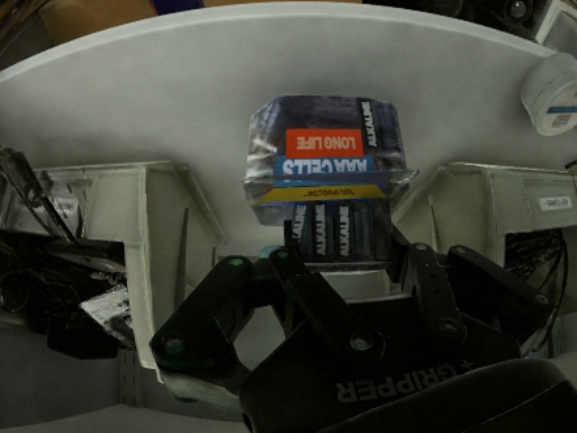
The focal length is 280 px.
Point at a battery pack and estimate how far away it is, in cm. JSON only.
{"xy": [339, 192], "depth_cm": 12.2}
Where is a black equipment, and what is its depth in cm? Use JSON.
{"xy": [513, 11], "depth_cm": 27.0}
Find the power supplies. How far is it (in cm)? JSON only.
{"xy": [111, 311], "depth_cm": 17.6}
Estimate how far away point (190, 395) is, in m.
0.06
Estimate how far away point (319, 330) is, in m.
0.07
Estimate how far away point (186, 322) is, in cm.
7.4
